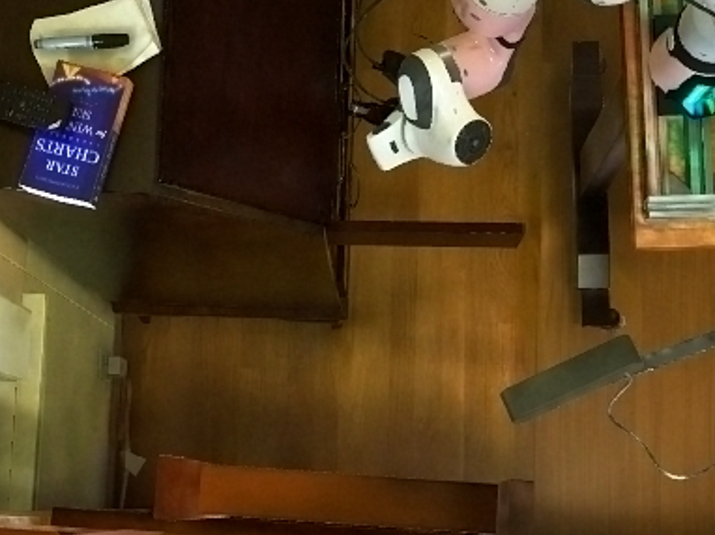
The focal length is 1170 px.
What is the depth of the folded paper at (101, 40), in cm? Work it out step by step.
Real size ~ 18.0 cm
Edge pixels: (35, 59), (155, 25)
Size in the image = sqrt((155 - 35)**2 + (59 - 25)**2) = 125 px
Distance = focal length * real size / size in the image = 1170 * 18.0 / 125 = 168.5 cm
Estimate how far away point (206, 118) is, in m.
1.737
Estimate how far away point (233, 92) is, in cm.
177.5
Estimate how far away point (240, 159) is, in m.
1.776
